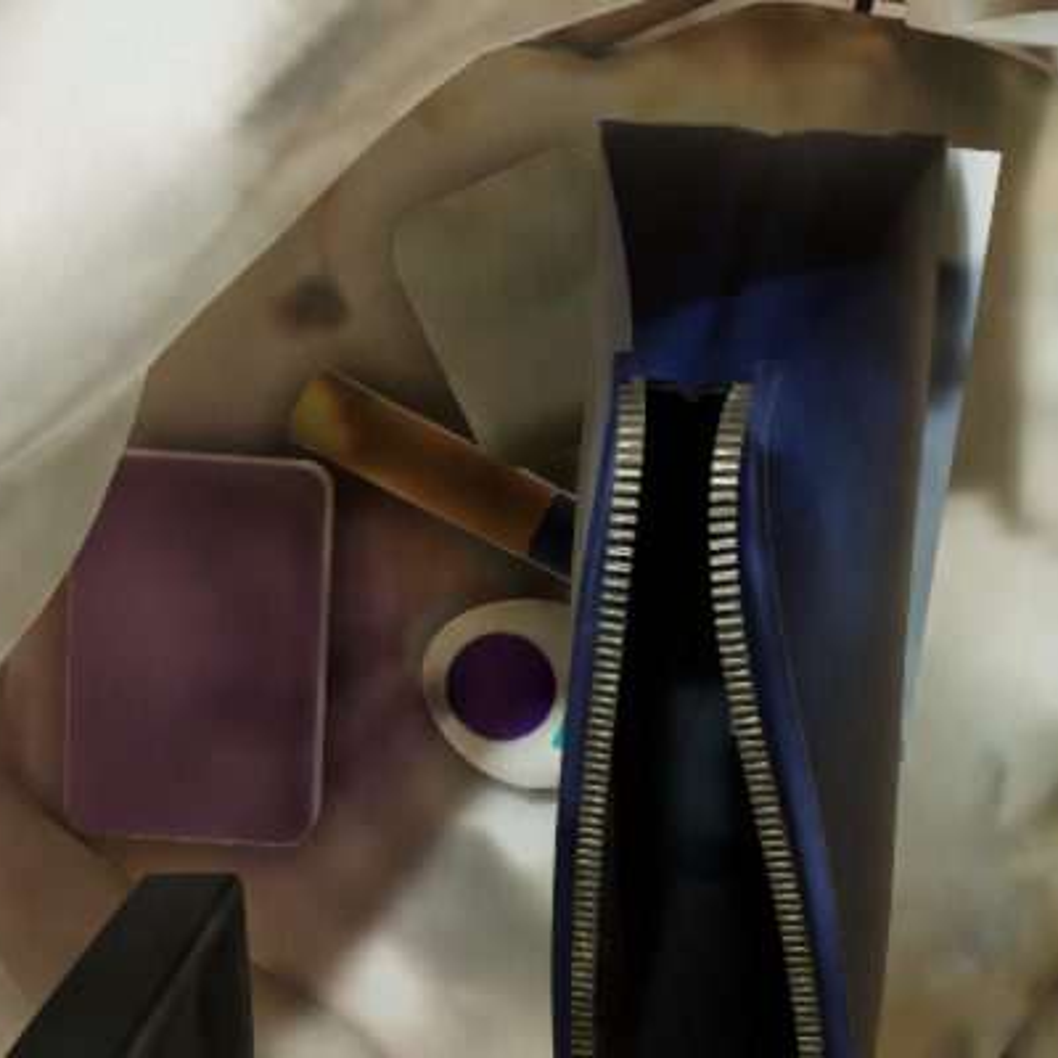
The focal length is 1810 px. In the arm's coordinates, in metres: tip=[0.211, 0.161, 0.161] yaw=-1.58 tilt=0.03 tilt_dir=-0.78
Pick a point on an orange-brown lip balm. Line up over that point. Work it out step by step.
Orange-brown lip balm: at (421, 464)
Where the gripper would land: (652, 546)
Gap right in the picture ≈ -0.045 m
Gap up in the picture ≈ 0.014 m
Picture right, in the arm's axes = (cos(yaw), sin(yaw)) = (cos(-1.58), sin(-1.58)) = (-0.009, -1.000)
Picture up, in the arm's axes = (-sin(yaw), cos(yaw)) = (1.000, -0.009)
Move = gap right × picture right + gap up × picture up = -0.045 × (-0.009, -1.000) + 0.014 × (1.000, -0.009) = (0.014, 0.045) m
Target = tip + move = (0.211, 0.161) + (0.014, 0.045) = (0.225, 0.206) m
Length of the move = √(0.014² + 0.045²) = 0.047 m
Lined up to begin with (within 0.02 m)? 0.047 ≥ 0.02, so no
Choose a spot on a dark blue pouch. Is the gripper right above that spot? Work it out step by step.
Dark blue pouch: at (765, 252)
Where the gripper would land: (652, 546)
Gap right in the picture ≈ 0.014 m
Gap up in the picture ≈ 0.055 m
Picture right, in the arm's axes = (cos(yaw), sin(yaw)) = (cos(-1.58), sin(-1.58)) = (-0.009, -1.000)
Picture up, in the arm's axes = (-sin(yaw), cos(yaw)) = (1.000, -0.009)
Move = gap right × picture right + gap up × picture up = 0.014 × (-0.009, -1.000) + 0.055 × (1.000, -0.009) = (0.055, -0.014) m
Target = tip + move = (0.211, 0.161) + (0.055, -0.014) = (0.266, 0.147) m
Length of the move = √(0.055² + (-0.014)²) = 0.057 m
Lined up (within 0.02 m)? 0.057 ≥ 0.02, so no
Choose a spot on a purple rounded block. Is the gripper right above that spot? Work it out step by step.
Purple rounded block: at (234, 667)
Where the gripper would land: (652, 546)
Gap right in the picture ≈ -0.083 m
Gap up in the picture ≈ -0.027 m
Picture right, in the arm's axes = (cos(yaw), sin(yaw)) = (cos(-1.58), sin(-1.58)) = (-0.009, -1.000)
Picture up, in the arm's axes = (-sin(yaw), cos(yaw)) = (1.000, -0.009)
Move = gap right × picture right + gap up × picture up = -0.083 × (-0.009, -1.000) + (-0.027) × (1.000, -0.009) = (-0.026, 0.083) m
Target = tip + move = (0.211, 0.161) + (-0.026, 0.083) = (0.185, 0.244) m
Length of the move = √((-0.026)² + 0.083²) = 0.087 m
Lined up (within 0.02 m)? 0.087 ≥ 0.02, so no
